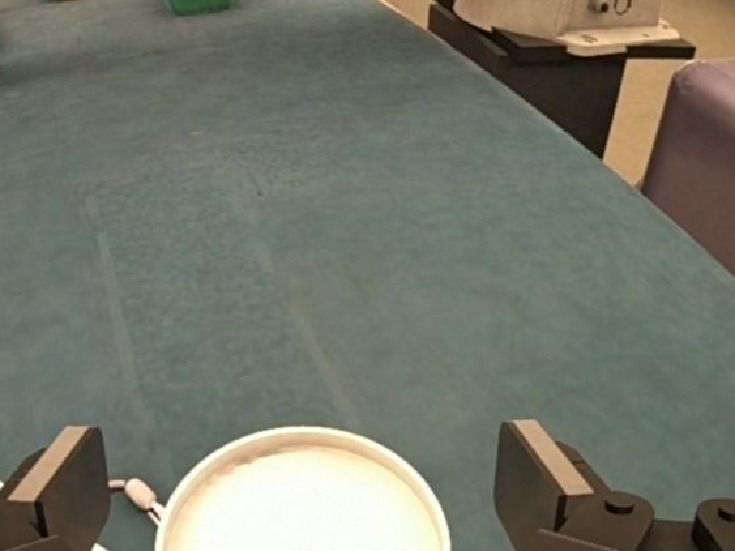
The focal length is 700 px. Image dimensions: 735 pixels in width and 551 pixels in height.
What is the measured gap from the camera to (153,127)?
1.395 feet

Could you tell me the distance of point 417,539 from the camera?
123 mm

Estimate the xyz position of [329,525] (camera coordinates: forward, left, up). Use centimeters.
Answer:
(12.4, 0.7, -4.7)

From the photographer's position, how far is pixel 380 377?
0.271 metres

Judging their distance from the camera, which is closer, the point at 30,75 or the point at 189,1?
the point at 30,75

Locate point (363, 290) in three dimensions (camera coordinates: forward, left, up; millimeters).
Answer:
(311, 2, -7)

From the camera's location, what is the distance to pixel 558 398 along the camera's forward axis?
0.267 metres

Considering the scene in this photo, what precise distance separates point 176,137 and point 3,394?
214mm

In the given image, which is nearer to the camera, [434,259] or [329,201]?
[434,259]

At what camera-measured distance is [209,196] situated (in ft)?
1.195

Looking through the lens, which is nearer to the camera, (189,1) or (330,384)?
(330,384)

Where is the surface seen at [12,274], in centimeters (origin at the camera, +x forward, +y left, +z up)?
(30.8, 17.2, 0.2)

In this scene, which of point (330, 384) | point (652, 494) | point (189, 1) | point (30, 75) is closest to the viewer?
point (652, 494)

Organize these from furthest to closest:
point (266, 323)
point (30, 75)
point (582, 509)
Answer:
point (30, 75) → point (266, 323) → point (582, 509)

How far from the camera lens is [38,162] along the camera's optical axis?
390mm

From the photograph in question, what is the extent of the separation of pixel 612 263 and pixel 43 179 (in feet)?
1.047

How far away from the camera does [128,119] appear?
434 mm

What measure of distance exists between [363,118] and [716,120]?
0.280m

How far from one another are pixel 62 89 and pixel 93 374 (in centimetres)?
30.2

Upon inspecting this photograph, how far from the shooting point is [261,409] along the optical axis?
0.837ft

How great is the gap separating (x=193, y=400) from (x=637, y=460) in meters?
0.172

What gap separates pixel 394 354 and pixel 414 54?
12.99 inches

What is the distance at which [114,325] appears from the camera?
0.285 metres
